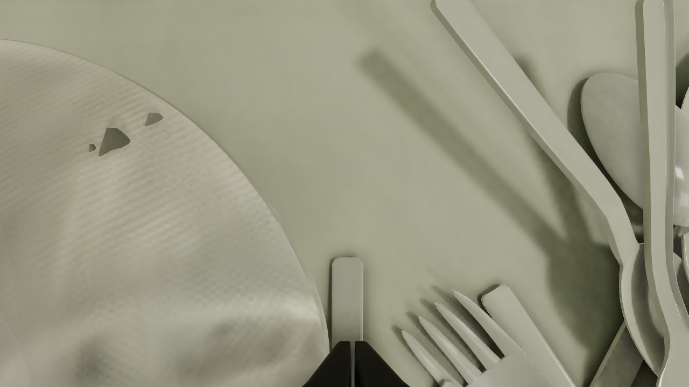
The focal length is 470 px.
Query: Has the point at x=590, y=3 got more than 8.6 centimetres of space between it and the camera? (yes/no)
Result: yes
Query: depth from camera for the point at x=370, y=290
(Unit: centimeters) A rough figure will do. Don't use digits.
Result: fourteen centimetres
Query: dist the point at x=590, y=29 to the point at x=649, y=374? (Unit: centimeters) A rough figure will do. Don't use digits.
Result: eleven centimetres
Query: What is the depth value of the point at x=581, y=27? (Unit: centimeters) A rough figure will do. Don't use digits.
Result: sixteen centimetres
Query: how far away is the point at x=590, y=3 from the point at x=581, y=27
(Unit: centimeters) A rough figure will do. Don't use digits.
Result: one centimetre
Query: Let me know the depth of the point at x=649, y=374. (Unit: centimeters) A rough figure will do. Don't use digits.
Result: fourteen centimetres
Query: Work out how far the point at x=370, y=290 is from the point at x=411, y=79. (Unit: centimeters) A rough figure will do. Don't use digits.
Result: seven centimetres
